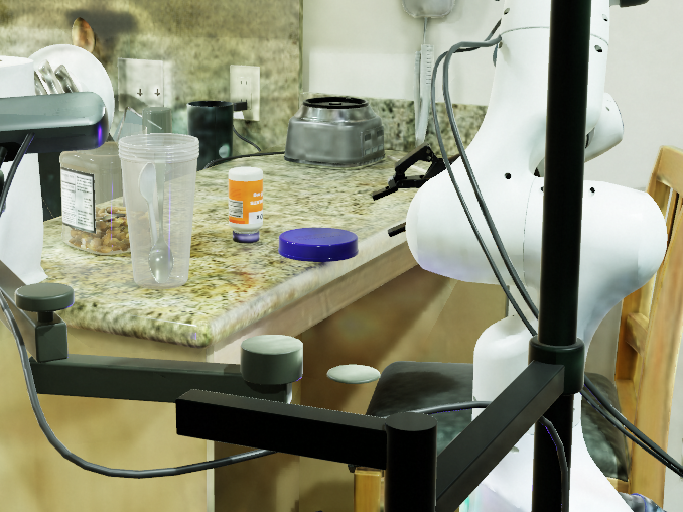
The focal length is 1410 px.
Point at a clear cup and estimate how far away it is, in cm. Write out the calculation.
Pixel: (159, 220)
Opposite edges: (159, 133), (159, 289)
Apparent size = 289 - 133 = 156 px
Real size ≈ 20.6 cm
Depth = focal length * real size / apparent size = 1410 * 20.6 / 156 = 186.2 cm
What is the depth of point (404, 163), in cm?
196.9
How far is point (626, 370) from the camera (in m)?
2.582
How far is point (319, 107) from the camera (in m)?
2.631
